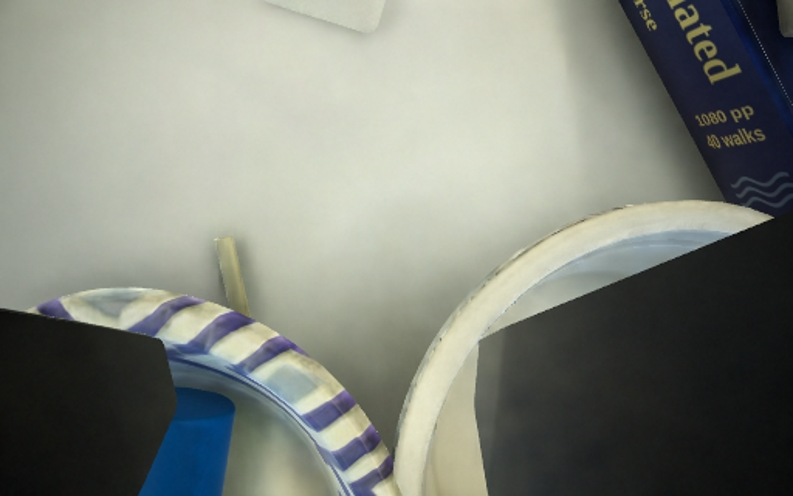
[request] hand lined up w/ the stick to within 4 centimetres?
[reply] No.
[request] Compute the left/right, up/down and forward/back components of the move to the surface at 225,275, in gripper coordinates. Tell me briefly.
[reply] Go 4.4 centimetres left, 4.7 centimetres down and 9.9 centimetres forward.
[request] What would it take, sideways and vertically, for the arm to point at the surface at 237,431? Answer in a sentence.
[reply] To point right at the surface at 237,431, I need to shift 3.9 centimetres left and 8.5 centimetres down.
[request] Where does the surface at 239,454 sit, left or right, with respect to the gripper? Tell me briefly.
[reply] The surface at 239,454 is positioned to the gripper's left.
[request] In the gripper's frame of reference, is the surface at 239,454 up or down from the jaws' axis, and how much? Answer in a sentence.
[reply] In the end effector frame, the vertical misalignment between the approach axis and the surface at 239,454 is 9.2 centimetres down.
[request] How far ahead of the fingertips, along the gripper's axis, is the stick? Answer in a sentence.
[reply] In the gripper's forward direction, the gap from the tips to the stick measures 10.3 centimetres.
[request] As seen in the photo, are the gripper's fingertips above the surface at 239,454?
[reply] Yes.
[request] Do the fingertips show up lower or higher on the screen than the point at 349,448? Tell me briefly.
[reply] The fingertips are higher in the picture.
